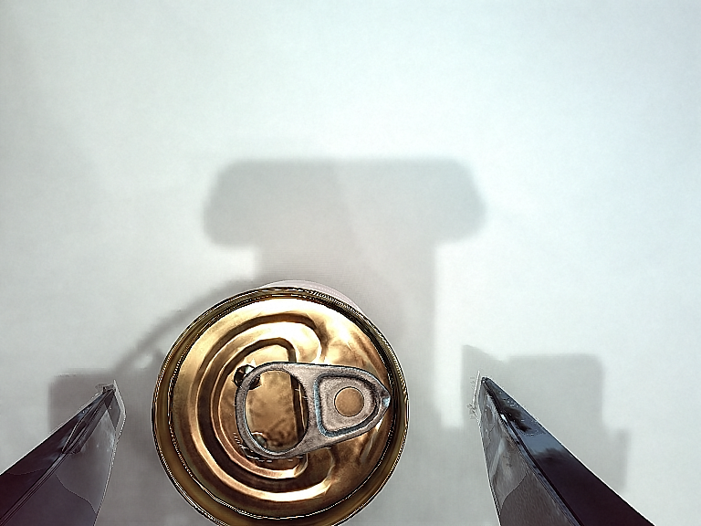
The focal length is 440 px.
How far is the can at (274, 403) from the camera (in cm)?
9.3
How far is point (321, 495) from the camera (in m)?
0.097
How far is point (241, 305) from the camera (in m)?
0.095
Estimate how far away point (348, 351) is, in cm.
9.6
